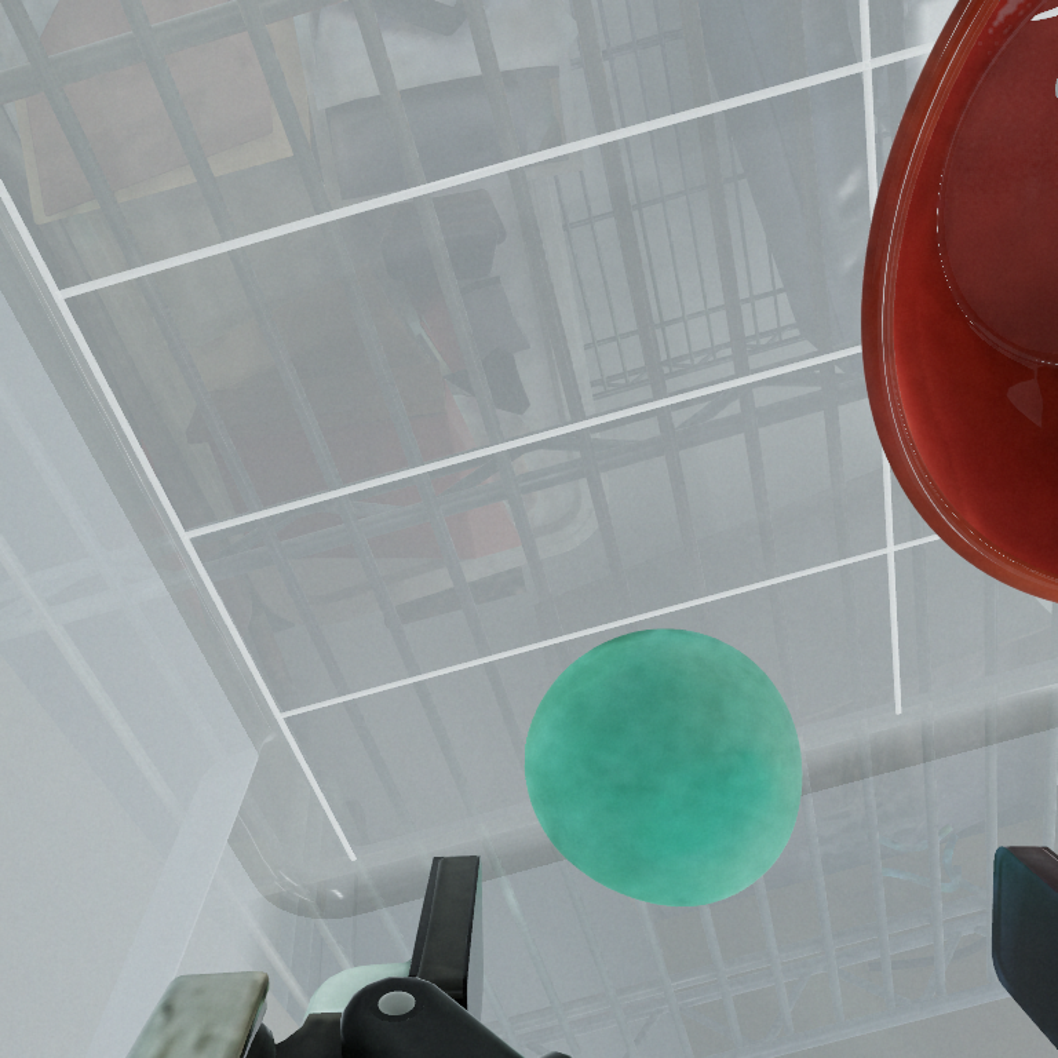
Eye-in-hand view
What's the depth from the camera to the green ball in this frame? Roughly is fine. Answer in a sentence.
That's 8 inches.
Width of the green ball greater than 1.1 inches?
Yes.
